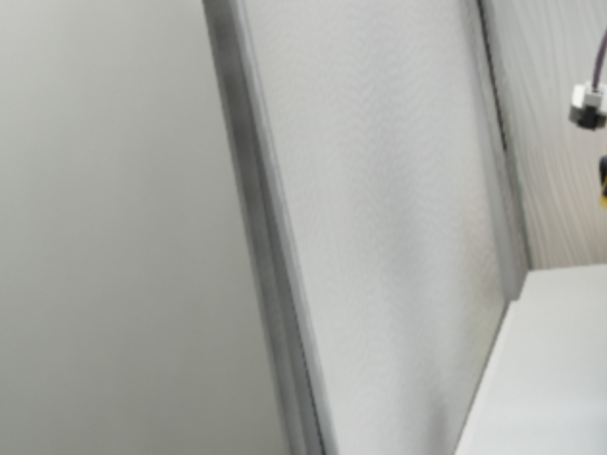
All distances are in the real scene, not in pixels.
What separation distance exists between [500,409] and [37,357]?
691mm

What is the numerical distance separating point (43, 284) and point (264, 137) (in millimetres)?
1216

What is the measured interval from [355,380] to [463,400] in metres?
0.613

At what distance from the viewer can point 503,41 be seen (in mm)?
3825

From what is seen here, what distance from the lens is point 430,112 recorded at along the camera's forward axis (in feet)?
11.569

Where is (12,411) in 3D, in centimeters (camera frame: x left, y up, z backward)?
(39.1, -24.7, -361.6)

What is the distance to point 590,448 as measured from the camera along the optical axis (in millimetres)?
3265

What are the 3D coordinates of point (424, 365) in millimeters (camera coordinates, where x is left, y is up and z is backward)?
(-152, -173, -3363)

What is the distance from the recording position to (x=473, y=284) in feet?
12.198

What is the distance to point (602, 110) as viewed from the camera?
2.882m

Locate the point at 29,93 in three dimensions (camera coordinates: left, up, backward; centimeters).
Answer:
(38.5, 18.9, -377.6)

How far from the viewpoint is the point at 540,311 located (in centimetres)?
371.0

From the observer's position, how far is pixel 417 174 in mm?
3411

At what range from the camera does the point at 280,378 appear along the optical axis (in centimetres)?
268.4

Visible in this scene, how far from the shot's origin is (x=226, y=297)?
462.3 cm
